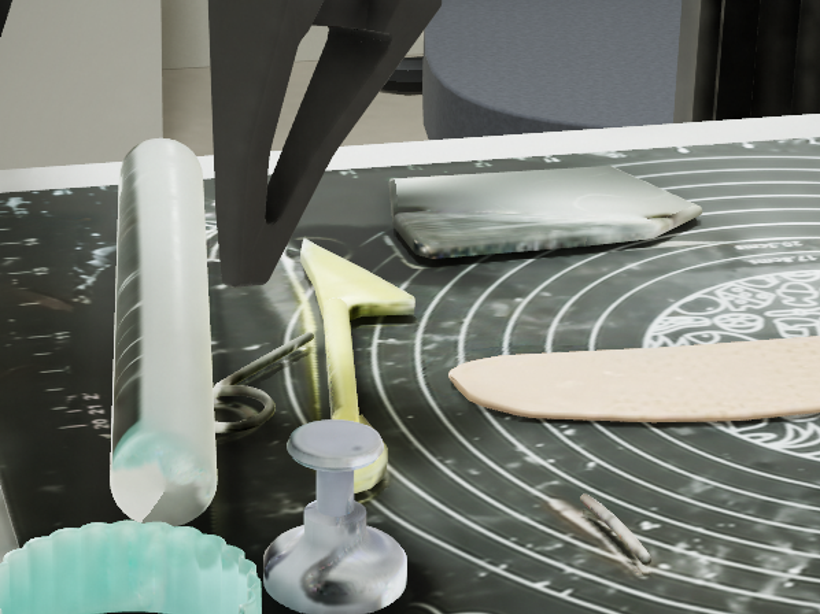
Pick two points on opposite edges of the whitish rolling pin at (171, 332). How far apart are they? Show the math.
Actual size ≈ 2.7 cm
Endpoints: (114, 332), (209, 332)
Size in the image = 209 − 114 = 95 px
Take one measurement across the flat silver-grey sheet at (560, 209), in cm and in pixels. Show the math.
Actual size ≈ 10.3 cm
Endpoints: (392, 219), (690, 202)
Size in the image = √((690 − 392)² + (219 − 202)²) = 298 px
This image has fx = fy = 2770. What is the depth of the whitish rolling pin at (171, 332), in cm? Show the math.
Distance from the camera = focal length × actual size ÷ size in the image = 2770 × 2.7 ÷ 95 = 78.7 cm
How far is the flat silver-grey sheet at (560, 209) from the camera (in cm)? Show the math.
Distance from the camera = focal length × actual size ÷ size in the image = 2770 × 10.3 ÷ 298 = 95.7 cm
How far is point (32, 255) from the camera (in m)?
0.88
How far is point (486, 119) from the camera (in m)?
1.83
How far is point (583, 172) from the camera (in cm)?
95.1
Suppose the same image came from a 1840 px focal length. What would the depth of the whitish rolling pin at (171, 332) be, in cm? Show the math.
Distance from the camera = focal length × actual size ÷ size in the image = 1840 × 2.7 ÷ 95 = 52.3 cm
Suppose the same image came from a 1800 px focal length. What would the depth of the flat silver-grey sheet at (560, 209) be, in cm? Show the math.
Distance from the camera = focal length × actual size ÷ size in the image = 1800 × 10.3 ÷ 298 = 62.2 cm
